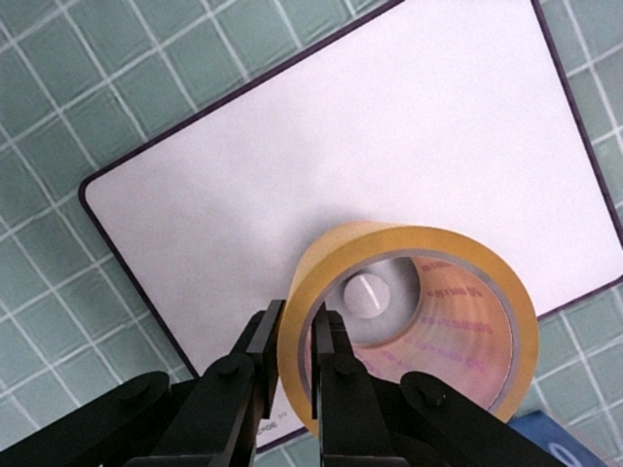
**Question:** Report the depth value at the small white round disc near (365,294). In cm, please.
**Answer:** around 11.1 centimeters

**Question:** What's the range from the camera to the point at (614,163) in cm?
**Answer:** around 12.1 centimeters

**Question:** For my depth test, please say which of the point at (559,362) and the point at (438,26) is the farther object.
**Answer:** the point at (559,362)

